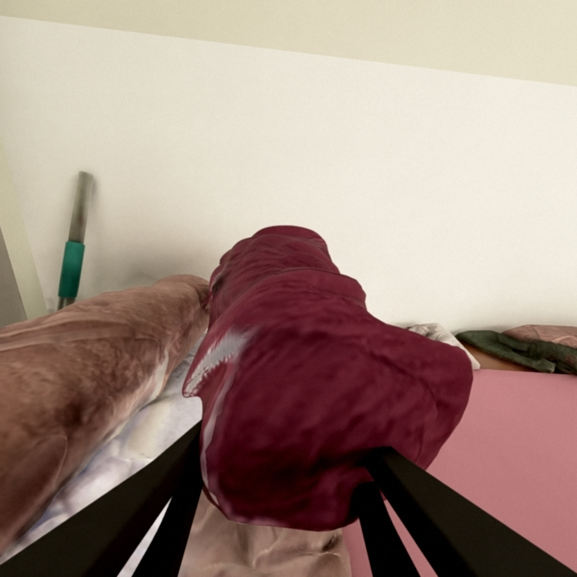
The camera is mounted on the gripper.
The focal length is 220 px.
How far from the camera would you say the spot at pixel 293,175 is? Use a full sentence.
The distance from the camera to the spot at pixel 293,175 is 47.0 cm.
How far from the camera would you say the rolled burgundy towel at 346,391 is? Use a full sentence.
The distance from the camera to the rolled burgundy towel at 346,391 is 6.6 cm.
How far from the camera would you say the metal handle at 79,207 is? Use a full sentence.
The distance from the camera to the metal handle at 79,207 is 40.8 cm.
How far from the camera would you say the dark green towel at 528,359 is? Use a full sentence.
The distance from the camera to the dark green towel at 528,359 is 49.6 cm.
